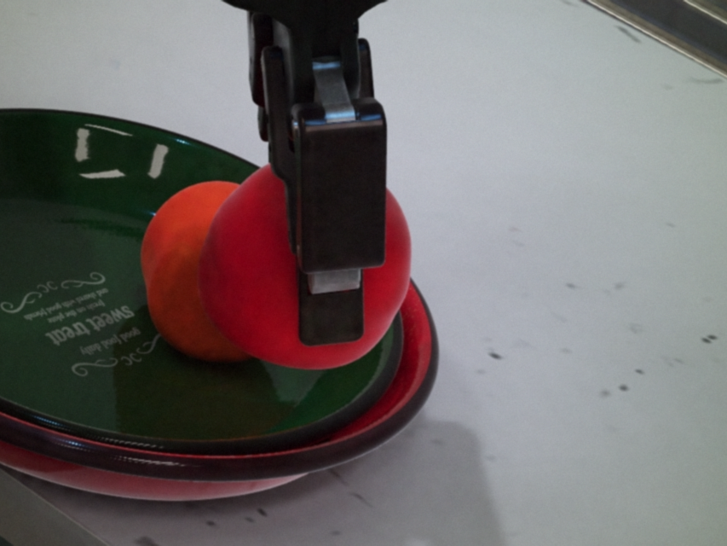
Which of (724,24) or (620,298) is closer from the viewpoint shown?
(620,298)

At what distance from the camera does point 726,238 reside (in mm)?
1278

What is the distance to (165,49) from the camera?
1.303 m

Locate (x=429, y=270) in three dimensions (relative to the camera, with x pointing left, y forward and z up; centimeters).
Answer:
(-2.9, 118.0, 0.1)

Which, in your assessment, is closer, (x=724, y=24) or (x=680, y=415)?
(x=680, y=415)

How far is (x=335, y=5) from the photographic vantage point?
33.48 inches

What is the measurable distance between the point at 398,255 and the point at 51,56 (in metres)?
0.392

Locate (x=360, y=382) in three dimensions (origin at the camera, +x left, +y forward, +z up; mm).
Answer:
(1, 1026, -41)

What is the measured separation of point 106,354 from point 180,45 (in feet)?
1.014

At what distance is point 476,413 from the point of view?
42.78 inches

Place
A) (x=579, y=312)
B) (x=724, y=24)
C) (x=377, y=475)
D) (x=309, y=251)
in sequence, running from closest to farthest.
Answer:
1. (x=309, y=251)
2. (x=377, y=475)
3. (x=579, y=312)
4. (x=724, y=24)

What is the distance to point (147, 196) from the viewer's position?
1126 millimetres

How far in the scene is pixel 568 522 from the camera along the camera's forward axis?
1035 mm

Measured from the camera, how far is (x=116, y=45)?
129.3 centimetres

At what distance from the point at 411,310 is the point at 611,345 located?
128 mm

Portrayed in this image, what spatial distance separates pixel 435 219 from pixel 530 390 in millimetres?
135

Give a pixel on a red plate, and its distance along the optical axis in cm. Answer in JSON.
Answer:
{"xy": [421, 367], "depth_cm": 103.0}

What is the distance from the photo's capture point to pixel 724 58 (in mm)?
1591
